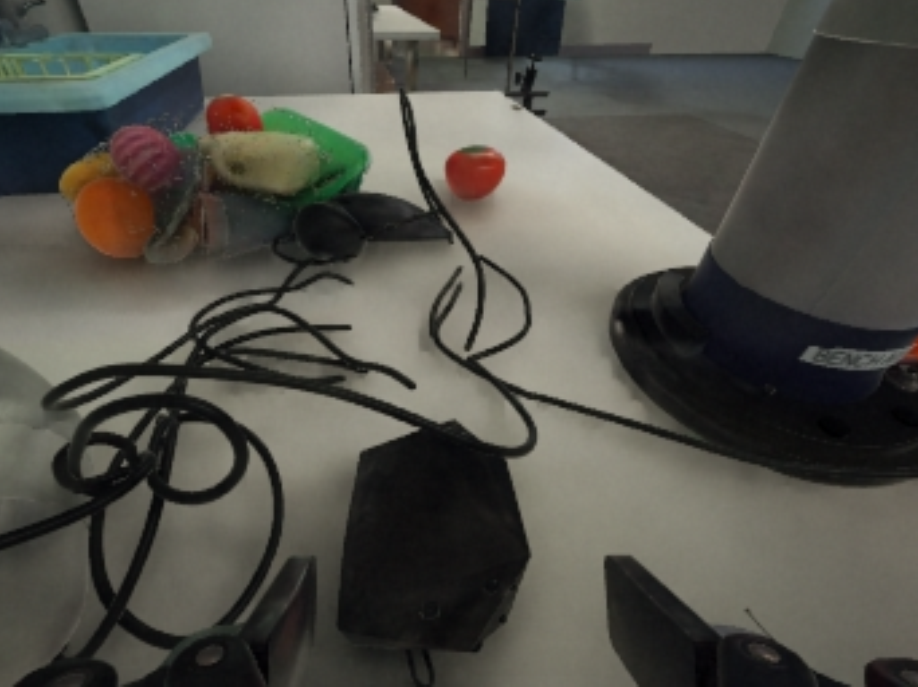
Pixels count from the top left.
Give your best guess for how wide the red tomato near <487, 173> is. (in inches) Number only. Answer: 2.2
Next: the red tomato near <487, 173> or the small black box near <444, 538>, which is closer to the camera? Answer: small black box
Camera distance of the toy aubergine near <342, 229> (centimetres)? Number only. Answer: 31.5
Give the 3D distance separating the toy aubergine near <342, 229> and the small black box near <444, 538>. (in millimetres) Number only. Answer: 228
